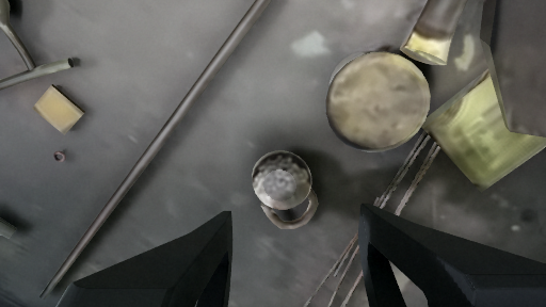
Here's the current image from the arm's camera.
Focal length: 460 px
Operator: Based on this photo, what's the distance between the small tan square block at x=68, y=114 and the round tan knob at x=391, y=96?
Robot: approximately 11.2 centimetres
Operator: What distance is the point at x=367, y=77 from the camera at?
Robot: approximately 13.9 centimetres
Operator: Is the small tan square block at x=68, y=114 at less than 10 centimetres from the camera?
Robot: no
